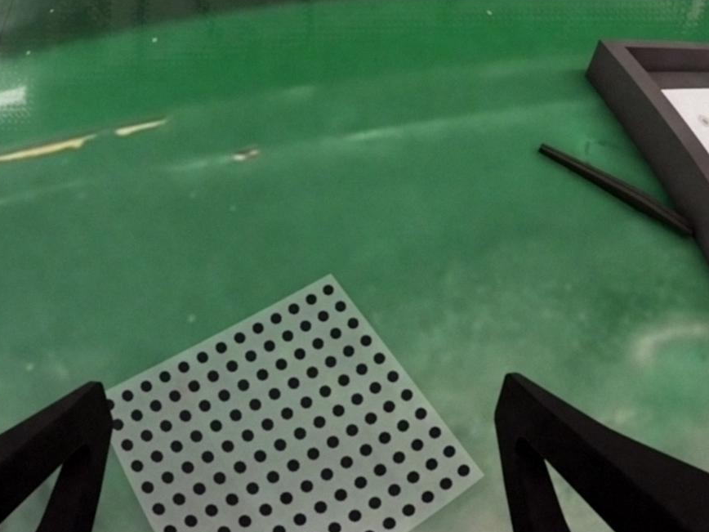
Q1. Estimate how far the spot at (x=193, y=525) sits to the left or right of the gripper tips. Write numbers in words.
A1. Four centimetres left

Q2. Find how much the spot at (x=193, y=525) is above or below the end effector axis, per the wrist camera. Write numbers in words.
A2. Ten centimetres down

Q3. What is the remaining forward travel for the fingers to reach the spot at (x=193, y=525)? Write numbers in words.
A3. Three centimetres

Q4. How far is the dotted square sheet at (x=300, y=383) beyond where the jaws currently end, along the gripper axis? Write numbers in words.
A4. Eight centimetres

